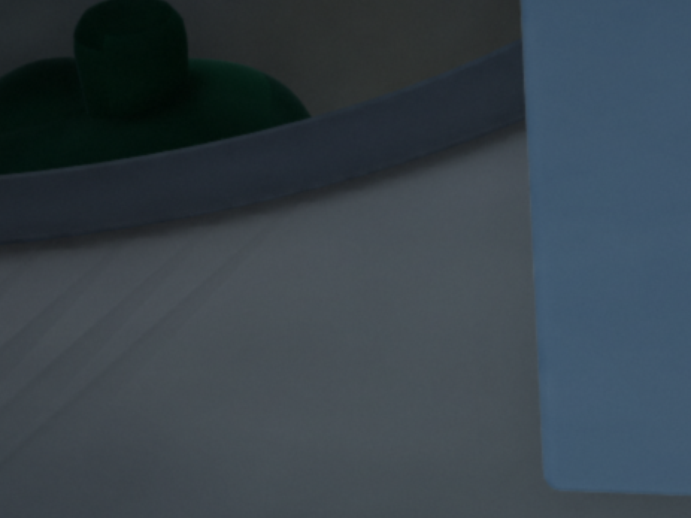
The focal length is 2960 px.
Point (149, 199) is at a depth of 24.1 cm.
Point (397, 405) is at a depth of 21.3 cm.
Point (666, 291) is at a depth of 14.5 cm.
